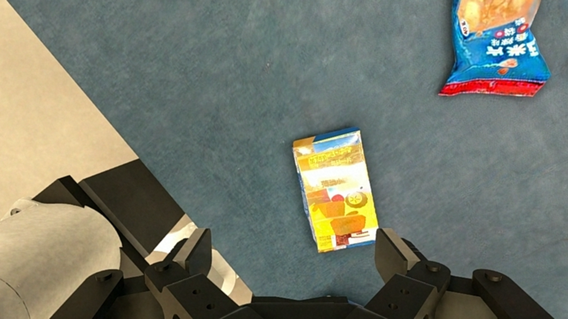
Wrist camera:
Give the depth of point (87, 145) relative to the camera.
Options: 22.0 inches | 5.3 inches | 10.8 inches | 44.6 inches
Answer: 44.6 inches
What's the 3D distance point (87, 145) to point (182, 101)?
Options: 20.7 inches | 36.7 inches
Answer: 36.7 inches
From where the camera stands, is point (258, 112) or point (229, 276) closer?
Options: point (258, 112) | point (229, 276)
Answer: point (258, 112)
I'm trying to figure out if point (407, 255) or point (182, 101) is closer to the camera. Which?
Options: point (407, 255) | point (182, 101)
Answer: point (407, 255)
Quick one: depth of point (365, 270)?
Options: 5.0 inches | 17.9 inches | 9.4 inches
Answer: 17.9 inches
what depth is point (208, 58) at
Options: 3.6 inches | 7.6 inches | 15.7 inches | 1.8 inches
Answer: 15.7 inches
